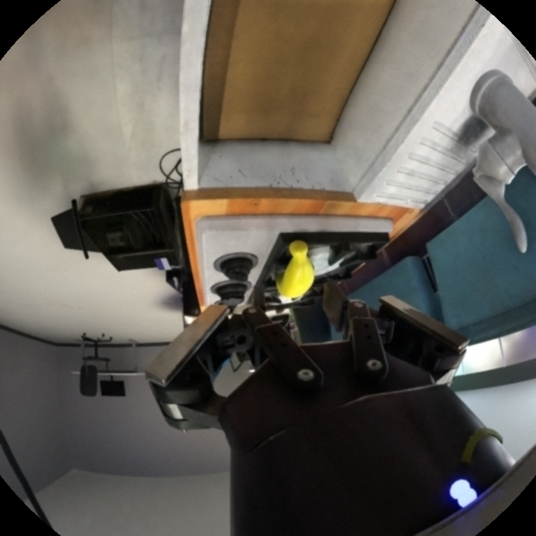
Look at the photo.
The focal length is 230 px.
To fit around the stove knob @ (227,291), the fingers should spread 4 cm.
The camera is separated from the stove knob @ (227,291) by 31 cm.
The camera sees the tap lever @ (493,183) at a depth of 10 cm.
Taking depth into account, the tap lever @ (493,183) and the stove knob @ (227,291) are 31 cm apart.
